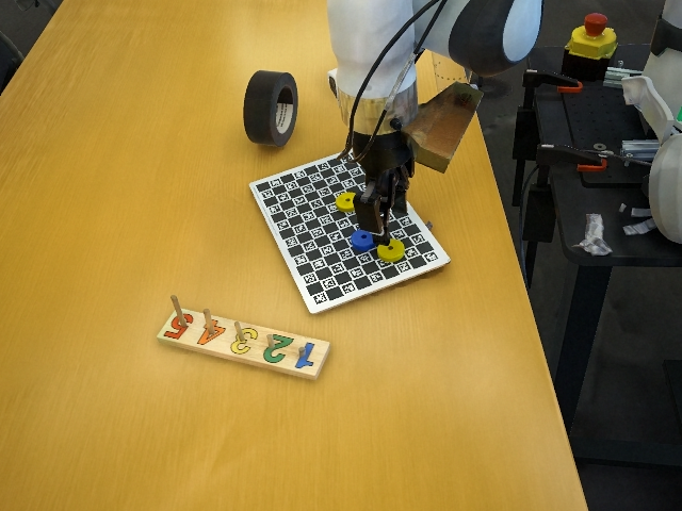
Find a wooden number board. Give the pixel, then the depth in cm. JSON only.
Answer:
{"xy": [303, 356], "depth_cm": 84.5}

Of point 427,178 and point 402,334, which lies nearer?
point 402,334

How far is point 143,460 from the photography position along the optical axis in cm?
76.9

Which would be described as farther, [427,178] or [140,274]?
[427,178]

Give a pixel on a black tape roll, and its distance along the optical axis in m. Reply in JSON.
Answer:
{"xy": [272, 128], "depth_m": 1.129}

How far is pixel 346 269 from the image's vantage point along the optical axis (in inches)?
37.30

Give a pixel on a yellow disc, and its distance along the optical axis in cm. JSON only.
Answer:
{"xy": [388, 256], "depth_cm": 94.2}

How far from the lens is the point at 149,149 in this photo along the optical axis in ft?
3.98

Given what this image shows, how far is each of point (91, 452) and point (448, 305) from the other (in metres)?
0.46

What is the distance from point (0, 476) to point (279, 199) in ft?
1.73

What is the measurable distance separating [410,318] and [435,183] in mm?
284

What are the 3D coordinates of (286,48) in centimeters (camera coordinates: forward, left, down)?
(145.5, 11.4, -43.1)

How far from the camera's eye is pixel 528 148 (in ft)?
4.29

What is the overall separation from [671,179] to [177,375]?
0.65 m

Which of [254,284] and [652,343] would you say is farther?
[652,343]

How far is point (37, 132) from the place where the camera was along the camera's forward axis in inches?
50.25

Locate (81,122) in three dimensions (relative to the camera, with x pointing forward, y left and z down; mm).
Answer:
(1291, 479, -245)

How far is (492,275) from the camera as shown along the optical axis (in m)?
0.94

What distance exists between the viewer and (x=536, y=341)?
0.85 meters

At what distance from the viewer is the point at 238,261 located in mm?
992
